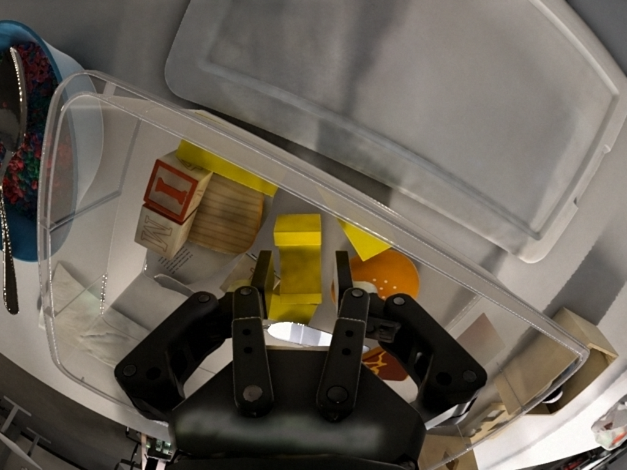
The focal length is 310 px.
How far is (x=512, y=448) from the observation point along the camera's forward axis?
0.502 meters

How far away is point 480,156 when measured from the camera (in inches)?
7.40

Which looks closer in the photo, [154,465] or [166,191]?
[166,191]

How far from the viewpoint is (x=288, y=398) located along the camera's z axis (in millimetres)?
89

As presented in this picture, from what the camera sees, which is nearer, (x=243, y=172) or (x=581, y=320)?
(x=243, y=172)

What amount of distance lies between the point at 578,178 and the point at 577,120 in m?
0.048

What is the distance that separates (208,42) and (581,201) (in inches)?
12.98

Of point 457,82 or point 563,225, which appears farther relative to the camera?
point 563,225

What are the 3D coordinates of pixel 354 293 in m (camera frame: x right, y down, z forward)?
(0.018, 0.026, 0.134)

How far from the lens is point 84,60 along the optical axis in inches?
6.19

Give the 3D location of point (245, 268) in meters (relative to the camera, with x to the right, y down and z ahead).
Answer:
(-0.044, 0.022, 0.198)

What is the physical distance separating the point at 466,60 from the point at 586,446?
1.593 metres

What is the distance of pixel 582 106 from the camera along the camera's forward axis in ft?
0.529

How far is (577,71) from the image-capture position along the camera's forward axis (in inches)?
5.87

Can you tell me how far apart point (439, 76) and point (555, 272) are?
0.235 m

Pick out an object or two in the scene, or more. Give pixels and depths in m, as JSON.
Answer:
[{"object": "yellow bridge block", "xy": [296, 267], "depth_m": 0.224}, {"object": "wooden alphabet block", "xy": [171, 179], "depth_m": 0.164}, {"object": "silver spoon", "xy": [19, 101], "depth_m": 0.125}]

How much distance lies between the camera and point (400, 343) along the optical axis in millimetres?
136

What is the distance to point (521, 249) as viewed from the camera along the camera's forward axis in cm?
21.7
